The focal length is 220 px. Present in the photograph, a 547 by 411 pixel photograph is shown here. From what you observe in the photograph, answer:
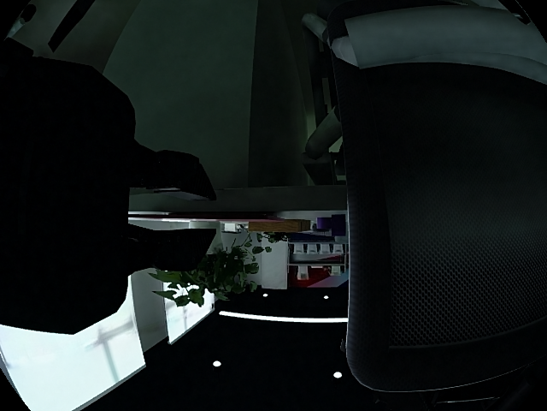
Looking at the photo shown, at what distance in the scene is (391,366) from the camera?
0.395ft

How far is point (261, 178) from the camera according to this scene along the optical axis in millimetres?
286

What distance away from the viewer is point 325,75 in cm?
47.0

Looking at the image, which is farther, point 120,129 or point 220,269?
point 220,269

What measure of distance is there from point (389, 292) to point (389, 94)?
0.673 feet

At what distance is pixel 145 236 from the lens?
97 mm

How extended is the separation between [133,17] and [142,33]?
164 mm

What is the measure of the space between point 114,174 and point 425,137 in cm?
25.1

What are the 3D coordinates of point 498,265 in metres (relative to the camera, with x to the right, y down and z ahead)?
(0.208, 0.056, 0.120)

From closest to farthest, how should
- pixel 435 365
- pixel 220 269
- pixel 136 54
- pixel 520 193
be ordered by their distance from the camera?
1. pixel 435 365
2. pixel 520 193
3. pixel 136 54
4. pixel 220 269

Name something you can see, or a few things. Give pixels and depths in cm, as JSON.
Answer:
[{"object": "potted green plant", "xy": [217, 274], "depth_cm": 74.6}, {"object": "purple spacer", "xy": [337, 220], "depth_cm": 25.9}, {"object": "pink plate", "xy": [268, 218], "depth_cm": 19.1}]

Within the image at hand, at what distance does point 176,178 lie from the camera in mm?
131

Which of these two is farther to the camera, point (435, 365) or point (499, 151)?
point (499, 151)

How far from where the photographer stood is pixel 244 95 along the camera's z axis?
0.809ft

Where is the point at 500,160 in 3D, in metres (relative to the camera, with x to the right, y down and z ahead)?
(0.248, -0.049, 0.143)

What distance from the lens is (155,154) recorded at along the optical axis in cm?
10.9

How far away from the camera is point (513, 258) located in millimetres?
114

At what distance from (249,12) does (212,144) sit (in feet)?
0.820
